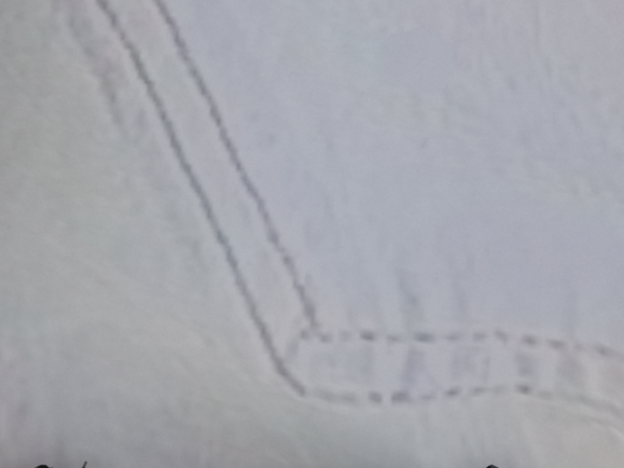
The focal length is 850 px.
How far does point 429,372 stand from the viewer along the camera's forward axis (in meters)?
0.102

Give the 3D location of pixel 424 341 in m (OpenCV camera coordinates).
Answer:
(0.014, 0.013, 0.103)

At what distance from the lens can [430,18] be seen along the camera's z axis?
0.384 ft

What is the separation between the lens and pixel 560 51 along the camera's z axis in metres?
0.116

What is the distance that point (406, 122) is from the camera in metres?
0.112

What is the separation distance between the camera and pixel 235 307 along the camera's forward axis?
0.338 ft

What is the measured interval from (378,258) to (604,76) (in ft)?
0.128

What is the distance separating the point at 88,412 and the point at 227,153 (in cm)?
3.7

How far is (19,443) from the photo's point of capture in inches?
3.76

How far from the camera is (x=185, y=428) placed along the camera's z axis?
0.097 m

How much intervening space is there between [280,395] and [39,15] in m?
0.060

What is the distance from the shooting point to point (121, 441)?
9.7 cm

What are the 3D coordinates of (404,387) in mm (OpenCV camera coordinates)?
(11, 18, 101)

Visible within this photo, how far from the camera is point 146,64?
112 millimetres

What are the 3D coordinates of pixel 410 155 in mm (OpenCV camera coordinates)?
(12, -10, 110)

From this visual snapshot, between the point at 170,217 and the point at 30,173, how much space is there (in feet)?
0.061

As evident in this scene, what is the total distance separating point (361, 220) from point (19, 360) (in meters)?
0.045

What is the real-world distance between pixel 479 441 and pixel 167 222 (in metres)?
0.046
